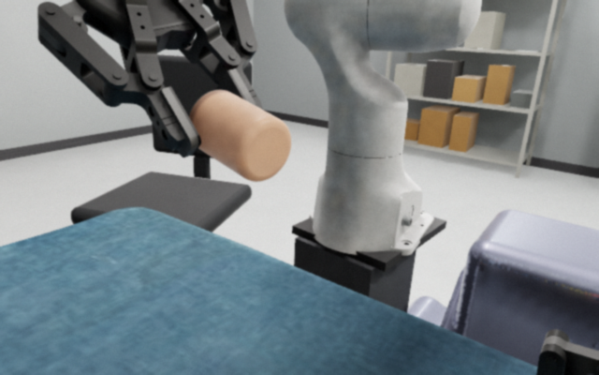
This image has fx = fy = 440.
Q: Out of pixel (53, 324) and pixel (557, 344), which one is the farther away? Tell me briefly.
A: Farther: pixel (53, 324)
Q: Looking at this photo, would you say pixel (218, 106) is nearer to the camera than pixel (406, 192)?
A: Yes
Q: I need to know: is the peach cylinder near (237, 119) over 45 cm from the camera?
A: No
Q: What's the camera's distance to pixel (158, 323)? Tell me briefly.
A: About 48 cm from the camera.
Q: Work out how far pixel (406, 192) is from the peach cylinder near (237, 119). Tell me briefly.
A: The distance is about 46 cm.
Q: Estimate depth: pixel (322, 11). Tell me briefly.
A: Maybe 57 cm.
